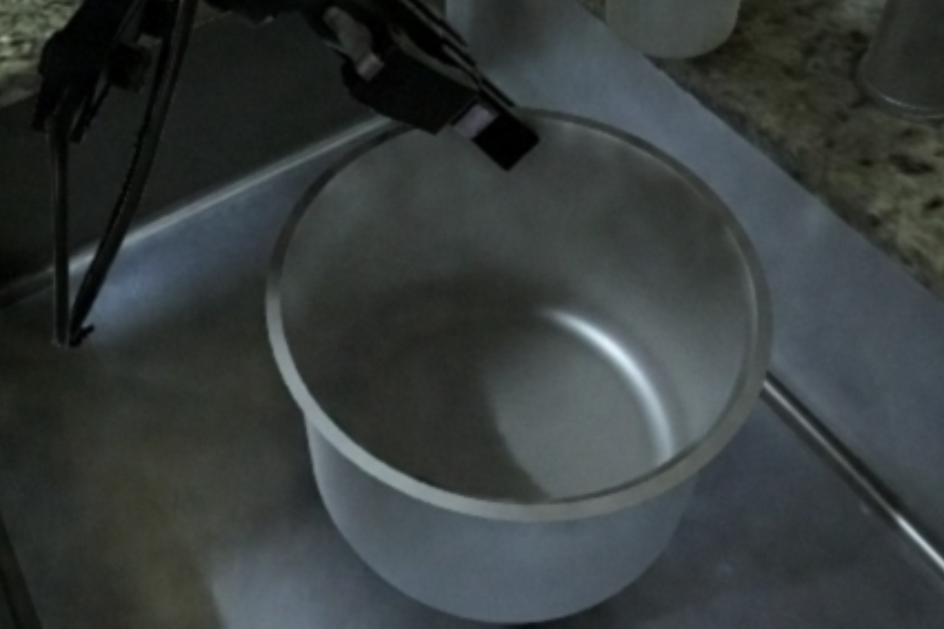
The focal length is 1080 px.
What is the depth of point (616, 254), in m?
0.52
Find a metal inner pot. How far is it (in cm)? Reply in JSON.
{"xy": [427, 327], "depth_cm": 57.2}
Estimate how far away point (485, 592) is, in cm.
43.6
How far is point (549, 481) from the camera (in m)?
0.51
